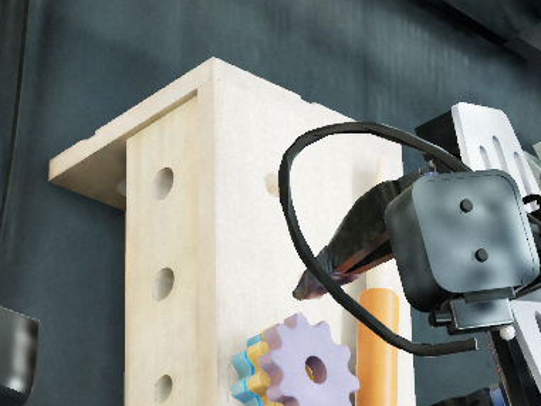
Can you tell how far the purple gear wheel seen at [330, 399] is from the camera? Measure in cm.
The depth is 103.1 centimetres.

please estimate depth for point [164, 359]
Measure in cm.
Roughly 106.8 centimetres.

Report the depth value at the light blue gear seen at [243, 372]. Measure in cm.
It's roughly 103.5 centimetres from the lens.

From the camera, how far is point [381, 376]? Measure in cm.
That's 107.5 centimetres.

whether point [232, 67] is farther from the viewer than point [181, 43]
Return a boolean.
False

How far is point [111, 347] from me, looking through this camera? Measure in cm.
The camera is 117.0 centimetres from point [111, 347].

